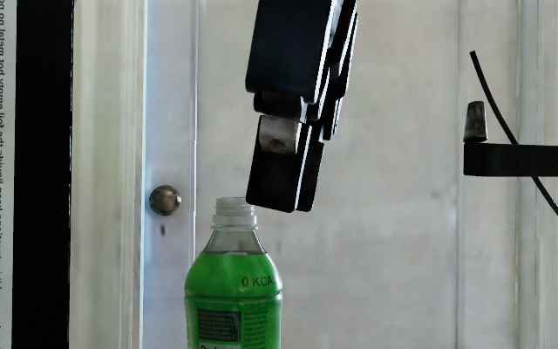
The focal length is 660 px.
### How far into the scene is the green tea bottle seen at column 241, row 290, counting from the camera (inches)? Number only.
16.3

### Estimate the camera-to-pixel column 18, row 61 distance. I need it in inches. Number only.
5.5

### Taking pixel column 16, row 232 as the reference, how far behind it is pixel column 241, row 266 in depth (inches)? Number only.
11.1

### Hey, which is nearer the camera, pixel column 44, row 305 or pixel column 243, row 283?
pixel column 44, row 305

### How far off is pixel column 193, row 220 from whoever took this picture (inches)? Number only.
48.3

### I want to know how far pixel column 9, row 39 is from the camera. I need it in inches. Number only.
5.4

